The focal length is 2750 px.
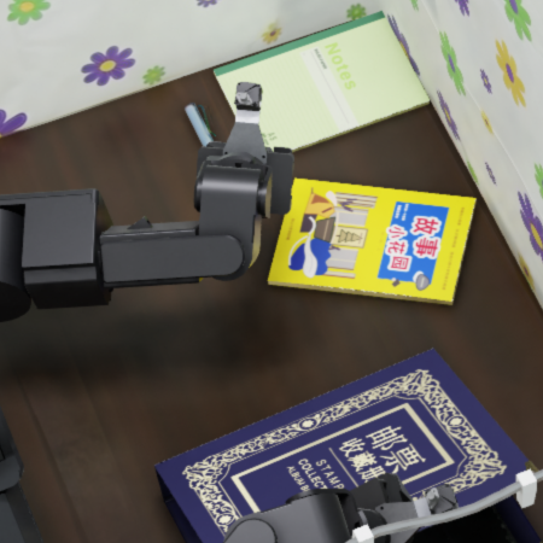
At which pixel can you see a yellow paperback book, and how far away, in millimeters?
(336,226), 3051 millimeters

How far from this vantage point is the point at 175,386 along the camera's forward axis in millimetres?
2954

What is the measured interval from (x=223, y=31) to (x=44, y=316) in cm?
42.0

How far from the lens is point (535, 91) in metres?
2.616

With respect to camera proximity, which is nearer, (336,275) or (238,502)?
(238,502)

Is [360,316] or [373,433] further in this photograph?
[360,316]

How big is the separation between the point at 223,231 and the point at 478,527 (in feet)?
1.310

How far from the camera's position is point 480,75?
279.2 centimetres

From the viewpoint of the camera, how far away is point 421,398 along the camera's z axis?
283.1 cm

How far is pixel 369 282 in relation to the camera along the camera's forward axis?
3002mm

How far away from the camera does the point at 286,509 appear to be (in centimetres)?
250.4

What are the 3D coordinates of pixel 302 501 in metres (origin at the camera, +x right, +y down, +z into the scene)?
(0.028, 0.209, 2.505)

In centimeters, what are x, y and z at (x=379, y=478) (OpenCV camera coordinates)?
(10.2, 19.6, 260.9)

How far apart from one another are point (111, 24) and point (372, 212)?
363mm

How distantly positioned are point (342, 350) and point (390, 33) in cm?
44.9

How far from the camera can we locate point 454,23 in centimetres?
282.9

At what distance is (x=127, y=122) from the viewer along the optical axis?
10.428ft
